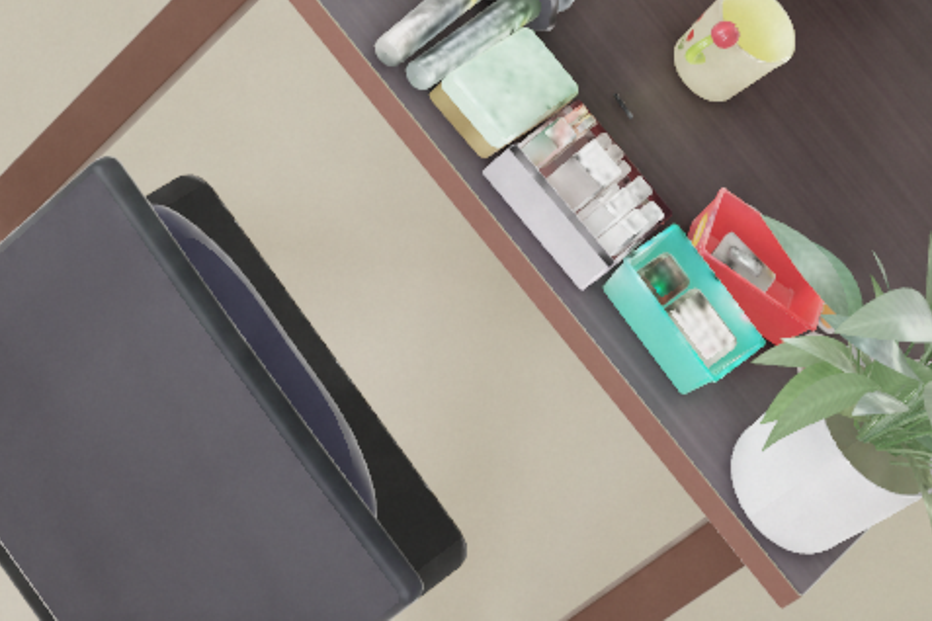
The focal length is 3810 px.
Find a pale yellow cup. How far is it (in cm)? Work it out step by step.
Position in the image: (757, 20)
Edge pixels: (691, 90), (779, 2)
Apparent size = √((779 - 691)² + (90 - 2)²) = 124 px
Real size ≈ 12.7 cm
Depth = focal length · real size / apparent size = 3810 · 12.7 / 124 = 390.2 cm
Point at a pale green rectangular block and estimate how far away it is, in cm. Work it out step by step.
Position in the image: (487, 82)
Edge pixels: (479, 54), (529, 130)
Apparent size = √((529 - 479)² + (130 - 54)²) = 91 px
Real size ≈ 8.9 cm
Depth = focal length · real size / apparent size = 3810 · 8.9 / 91 = 372.6 cm
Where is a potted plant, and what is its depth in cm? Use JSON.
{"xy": [884, 403], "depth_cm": 341.2}
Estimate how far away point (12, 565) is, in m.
3.48
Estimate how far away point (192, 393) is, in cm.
318.2
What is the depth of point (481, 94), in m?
3.67
